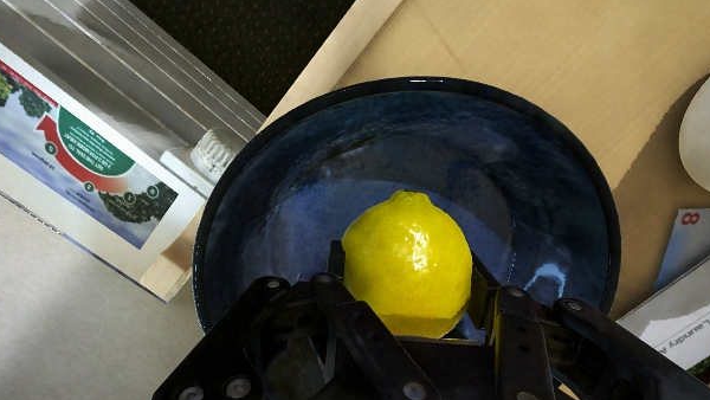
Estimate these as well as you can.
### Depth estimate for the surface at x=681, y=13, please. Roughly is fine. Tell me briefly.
Approximately 7 inches.

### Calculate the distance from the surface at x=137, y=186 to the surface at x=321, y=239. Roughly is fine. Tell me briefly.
Close to 8 inches.

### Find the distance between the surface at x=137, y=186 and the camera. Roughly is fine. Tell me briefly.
About 11 inches from the camera.

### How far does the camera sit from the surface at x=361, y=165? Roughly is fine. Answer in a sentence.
It's about 7 inches away.

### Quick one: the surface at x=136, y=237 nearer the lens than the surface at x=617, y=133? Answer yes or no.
No

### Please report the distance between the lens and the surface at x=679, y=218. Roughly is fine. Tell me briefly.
8 inches from the camera.

